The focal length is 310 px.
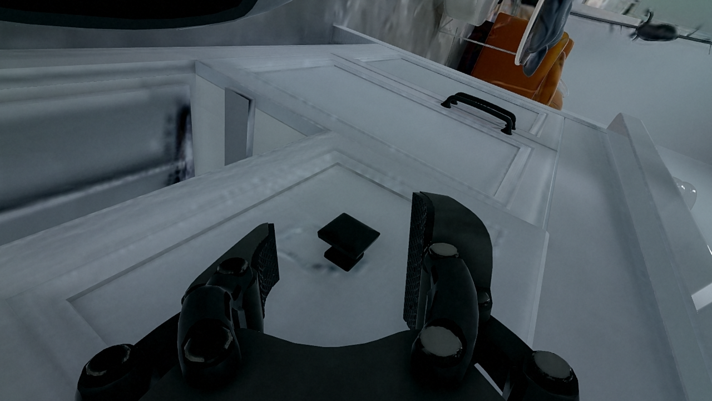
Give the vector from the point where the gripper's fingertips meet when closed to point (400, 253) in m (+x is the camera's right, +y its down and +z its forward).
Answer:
(0.034, 0.019, 0.056)

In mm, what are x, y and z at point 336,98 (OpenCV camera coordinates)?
(-27, -143, 440)

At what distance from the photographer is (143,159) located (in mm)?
410

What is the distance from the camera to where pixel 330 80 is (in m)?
0.501

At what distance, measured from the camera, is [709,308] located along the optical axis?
21.7 centimetres

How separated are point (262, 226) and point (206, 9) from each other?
308mm

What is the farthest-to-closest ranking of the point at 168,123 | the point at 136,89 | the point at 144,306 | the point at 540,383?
the point at 168,123 → the point at 136,89 → the point at 144,306 → the point at 540,383

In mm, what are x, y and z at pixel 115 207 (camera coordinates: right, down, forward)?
(-134, 4, 174)

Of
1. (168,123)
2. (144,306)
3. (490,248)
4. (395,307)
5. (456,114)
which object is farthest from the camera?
(456,114)

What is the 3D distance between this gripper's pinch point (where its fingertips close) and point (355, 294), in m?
0.042

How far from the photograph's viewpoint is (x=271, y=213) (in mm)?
206

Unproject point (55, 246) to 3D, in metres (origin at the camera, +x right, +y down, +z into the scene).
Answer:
(-0.141, 0.021, 0.146)

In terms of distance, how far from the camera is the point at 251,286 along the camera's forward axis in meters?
0.089

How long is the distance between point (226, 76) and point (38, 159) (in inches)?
8.28

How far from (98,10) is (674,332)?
50.4 centimetres

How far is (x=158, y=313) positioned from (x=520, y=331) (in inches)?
6.84

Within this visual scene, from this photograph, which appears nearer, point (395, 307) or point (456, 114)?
point (395, 307)

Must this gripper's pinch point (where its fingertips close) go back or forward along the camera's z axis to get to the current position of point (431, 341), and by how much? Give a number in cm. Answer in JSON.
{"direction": "back", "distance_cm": 8.7}

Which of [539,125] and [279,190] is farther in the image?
[539,125]

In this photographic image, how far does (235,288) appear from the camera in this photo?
8.0cm

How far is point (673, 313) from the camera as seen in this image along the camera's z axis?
0.221m

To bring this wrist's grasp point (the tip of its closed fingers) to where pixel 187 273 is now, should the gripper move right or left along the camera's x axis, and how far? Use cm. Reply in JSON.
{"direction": "left", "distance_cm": 7.8}

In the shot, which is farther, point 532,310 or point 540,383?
point 532,310

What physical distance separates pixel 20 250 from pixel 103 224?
31 millimetres

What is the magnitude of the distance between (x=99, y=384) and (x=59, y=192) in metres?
0.401

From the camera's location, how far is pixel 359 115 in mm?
410

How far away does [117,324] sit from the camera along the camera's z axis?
0.129m
